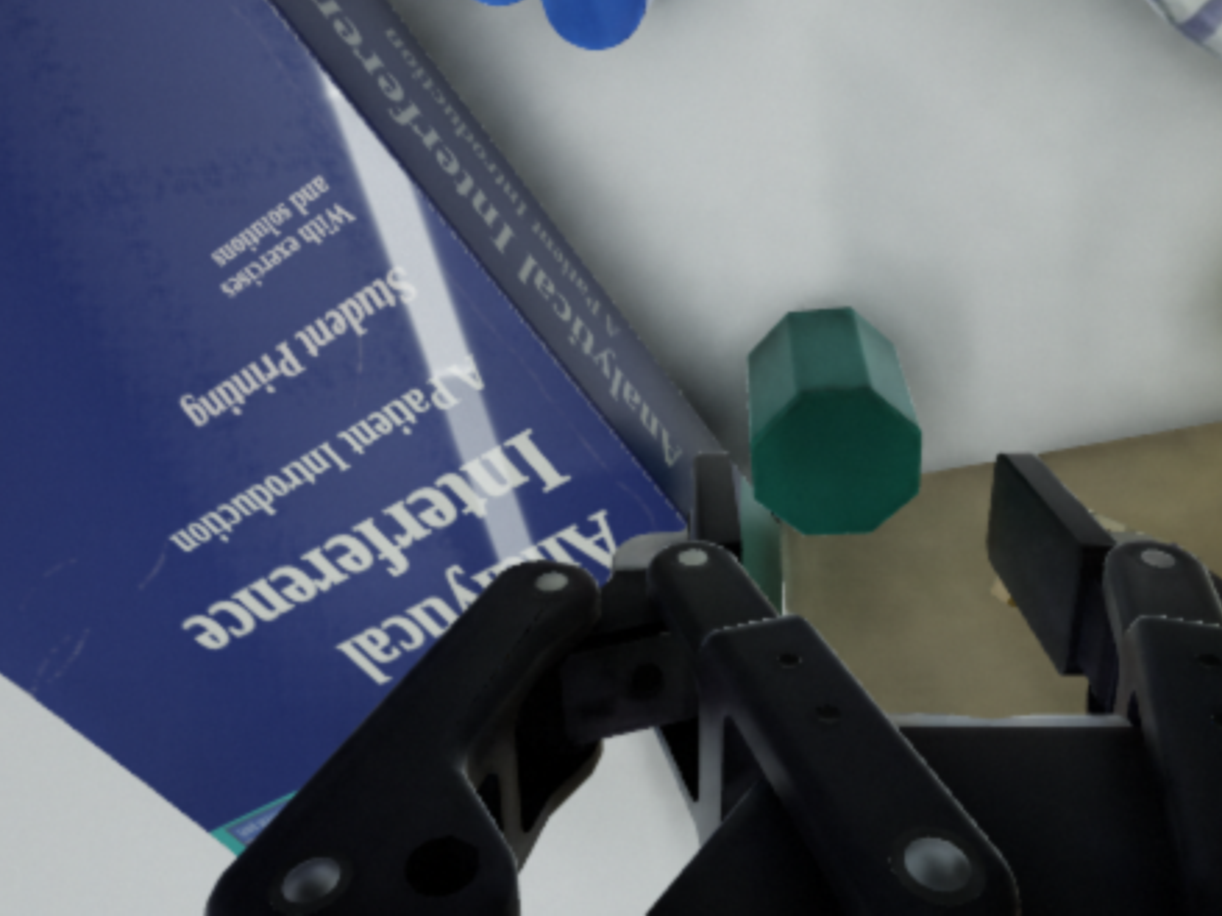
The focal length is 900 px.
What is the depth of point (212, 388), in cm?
19.2
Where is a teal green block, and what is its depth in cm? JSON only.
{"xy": [842, 471], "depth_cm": 19.8}
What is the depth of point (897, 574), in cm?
21.5
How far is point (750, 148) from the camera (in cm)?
20.5
